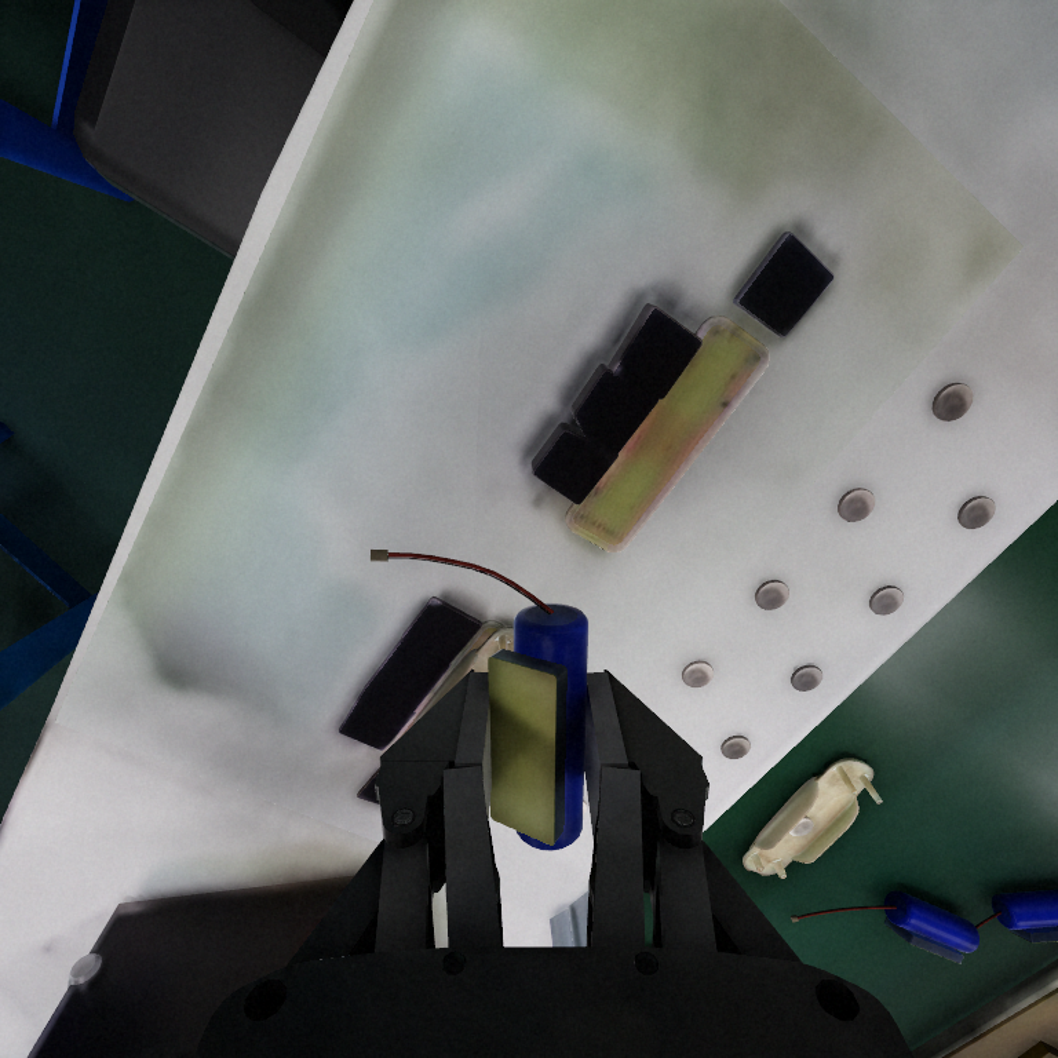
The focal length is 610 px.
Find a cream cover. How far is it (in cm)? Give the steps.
Location: (839, 791)
Opposite edges: (753, 871), (871, 767)
Size in pixels = √((871 - 753)² + (871 - 767)²) = 157 px
Real size ≈ 9.2 cm
Depth = focal length × real size / size in pixels = 610 × 9.2 / 157 = 35.7 cm
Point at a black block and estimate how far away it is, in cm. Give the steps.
Location: (427, 642)
Opposite edges: (385, 658), (429, 691)
Size in pixels = √((429 - 385)² + (691 - 658)²) = 55 px
Real size ≈ 2.7 cm
Depth = focal length × real size / size in pixels = 610 × 2.7 / 55 = 29.9 cm
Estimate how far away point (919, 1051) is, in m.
0.477
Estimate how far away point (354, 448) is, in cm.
23.5
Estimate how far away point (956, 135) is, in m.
0.201
